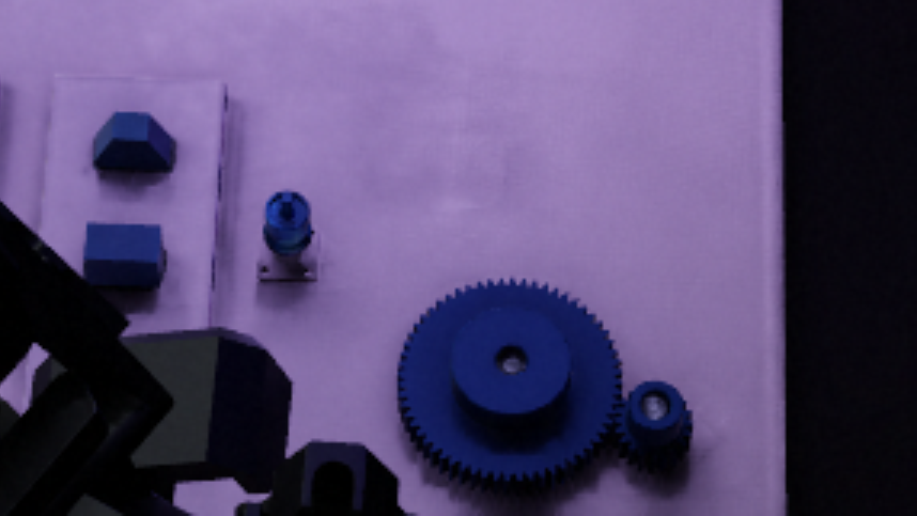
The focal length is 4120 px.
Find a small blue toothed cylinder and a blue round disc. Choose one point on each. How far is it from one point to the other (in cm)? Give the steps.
Small blue toothed cylinder: pixel (626, 437), depth: about 112.7 cm
Blue round disc: pixel (463, 376), depth: about 112.4 cm
Gap in the image plane: about 4.8 cm
Depth gap = 112.7 - 112.4 = 0.3 cm
Total distance = sqrt(gap in the image plane^2 + depth gap^2) = sqrt(4.8^2 + 0.3^2) = 4.8 cm
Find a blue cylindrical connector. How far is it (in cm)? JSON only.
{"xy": [290, 235], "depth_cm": 114.2}
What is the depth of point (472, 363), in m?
1.13
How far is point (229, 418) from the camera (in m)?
0.98
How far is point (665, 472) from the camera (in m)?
1.13
